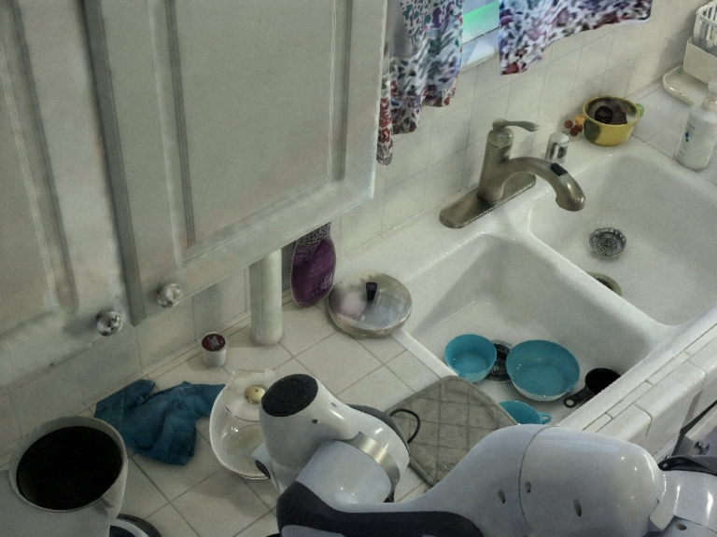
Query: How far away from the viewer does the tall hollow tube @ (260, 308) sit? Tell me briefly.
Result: Maybe 1.79 meters.
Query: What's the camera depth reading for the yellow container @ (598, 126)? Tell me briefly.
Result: The depth is 2.29 meters.
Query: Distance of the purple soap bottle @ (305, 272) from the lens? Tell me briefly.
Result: It's 1.86 meters away.
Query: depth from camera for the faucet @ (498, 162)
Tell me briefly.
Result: 2.08 meters, roughly.
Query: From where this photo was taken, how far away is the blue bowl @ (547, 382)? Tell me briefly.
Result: The camera is 2.08 meters from the blue bowl @ (547, 382).
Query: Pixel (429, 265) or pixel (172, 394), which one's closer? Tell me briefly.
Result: Going with pixel (172, 394).
